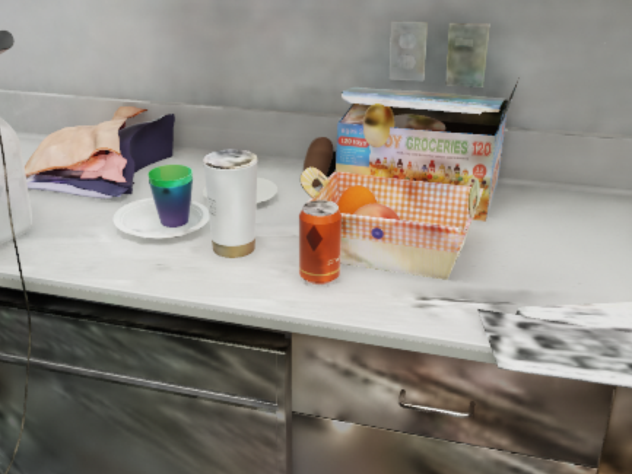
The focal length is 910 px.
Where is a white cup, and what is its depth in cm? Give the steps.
Pixel: (231, 232)
Opposite edges: (209, 210), (255, 210)
Span in the image = 255 − 209 = 46 px
True span ≈ 7.6 cm
Depth = focal length × true span ÷ span in the image = 910 × 7.6 ÷ 46 = 150.3 cm
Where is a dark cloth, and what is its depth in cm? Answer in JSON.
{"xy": [153, 149], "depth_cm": 191.3}
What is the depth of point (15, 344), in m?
1.57
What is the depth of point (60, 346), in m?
1.54
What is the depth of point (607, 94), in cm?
164.5
